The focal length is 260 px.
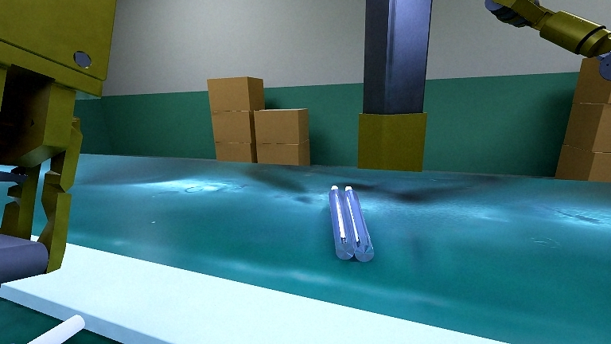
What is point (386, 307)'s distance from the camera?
0.469ft

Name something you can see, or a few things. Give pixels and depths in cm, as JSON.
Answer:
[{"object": "clear tube", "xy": [69, 327], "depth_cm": 12.6}]

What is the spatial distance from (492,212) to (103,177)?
0.541 metres

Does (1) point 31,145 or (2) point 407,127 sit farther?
(2) point 407,127

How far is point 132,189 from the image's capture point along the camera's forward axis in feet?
1.186

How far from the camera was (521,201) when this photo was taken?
0.278m

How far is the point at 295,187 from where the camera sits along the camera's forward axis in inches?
13.65

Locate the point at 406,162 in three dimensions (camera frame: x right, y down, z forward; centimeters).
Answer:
(27.9, -2.5, 71.2)

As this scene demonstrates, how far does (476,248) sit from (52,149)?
0.248 metres

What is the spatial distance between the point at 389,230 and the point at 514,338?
0.110 meters

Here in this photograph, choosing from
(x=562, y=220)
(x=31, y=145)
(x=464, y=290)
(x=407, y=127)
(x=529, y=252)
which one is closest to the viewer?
(x=31, y=145)

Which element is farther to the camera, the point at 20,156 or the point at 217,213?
the point at 217,213

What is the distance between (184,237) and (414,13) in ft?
2.287

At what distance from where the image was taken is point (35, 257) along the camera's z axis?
0.270ft

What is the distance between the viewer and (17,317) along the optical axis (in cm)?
14.9

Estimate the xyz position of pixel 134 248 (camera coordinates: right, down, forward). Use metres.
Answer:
(-0.138, 0.062, 0.210)

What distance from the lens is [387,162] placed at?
2.263ft

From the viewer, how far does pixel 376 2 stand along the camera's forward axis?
64.9 cm
